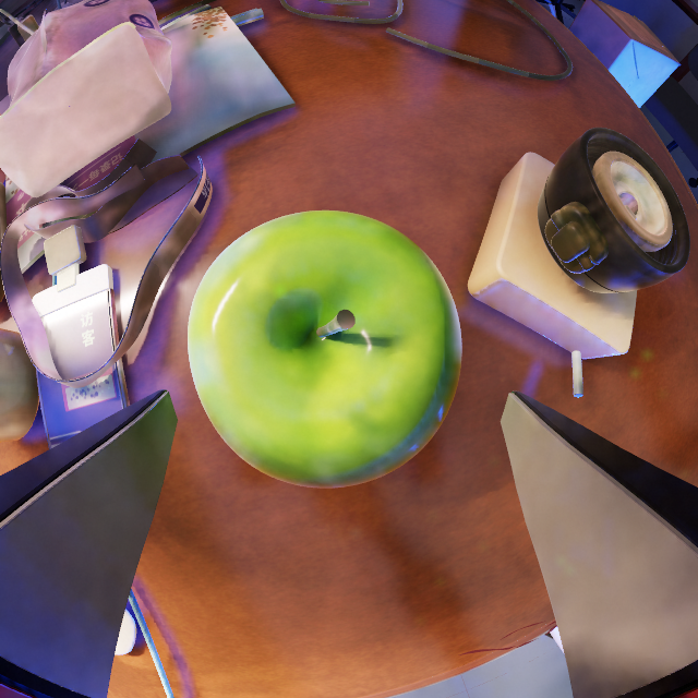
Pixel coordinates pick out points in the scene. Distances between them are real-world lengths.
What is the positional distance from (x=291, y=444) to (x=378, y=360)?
0.026 meters

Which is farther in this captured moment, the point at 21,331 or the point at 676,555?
the point at 21,331

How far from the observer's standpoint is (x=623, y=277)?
0.090m

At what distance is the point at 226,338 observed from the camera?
74 millimetres

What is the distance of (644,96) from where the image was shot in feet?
0.806

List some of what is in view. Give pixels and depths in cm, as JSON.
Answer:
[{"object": "lanyard", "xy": [128, 185], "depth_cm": 14.0}, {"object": "pink tissue pack", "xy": [106, 52], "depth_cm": 8.3}, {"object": "green apple", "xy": [323, 377], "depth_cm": 7.6}, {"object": "cable", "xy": [151, 642], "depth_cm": 11.4}, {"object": "black bottle cap", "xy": [604, 244], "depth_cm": 8.4}, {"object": "id badge", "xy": [75, 349], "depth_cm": 13.5}]

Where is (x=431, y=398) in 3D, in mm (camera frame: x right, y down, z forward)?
(19, 11, 77)

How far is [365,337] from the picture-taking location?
0.077 metres

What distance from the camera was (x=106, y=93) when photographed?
0.101 m

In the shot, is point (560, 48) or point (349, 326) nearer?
point (349, 326)

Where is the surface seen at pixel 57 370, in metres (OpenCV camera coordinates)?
(-0.151, 0.011, 0.132)

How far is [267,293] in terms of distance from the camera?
75 millimetres

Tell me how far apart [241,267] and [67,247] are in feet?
0.471

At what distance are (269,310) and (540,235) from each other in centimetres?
11.4

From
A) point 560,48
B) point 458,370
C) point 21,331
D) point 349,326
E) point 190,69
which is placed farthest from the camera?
point 560,48

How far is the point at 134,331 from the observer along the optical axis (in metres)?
0.134

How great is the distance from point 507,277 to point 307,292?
0.081 m

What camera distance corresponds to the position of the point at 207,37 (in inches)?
6.01
